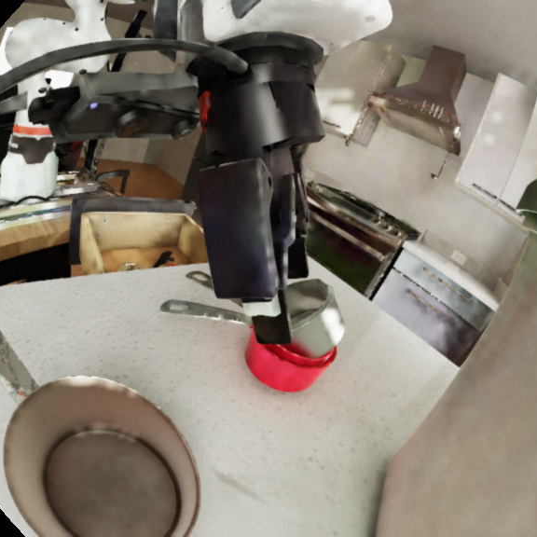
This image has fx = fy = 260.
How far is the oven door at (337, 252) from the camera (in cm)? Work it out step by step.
Physical size ≈ 28.8 cm
Endpoints: (329, 267), (351, 227)
Size in the image = √((351 - 329)² + (267 - 227)²) = 46 px
Distance = focal length × physical size / size in the image = 260 × 28.8 / 46 = 162.8 cm
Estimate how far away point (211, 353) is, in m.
0.20
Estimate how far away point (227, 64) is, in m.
0.09
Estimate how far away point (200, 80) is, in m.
0.12
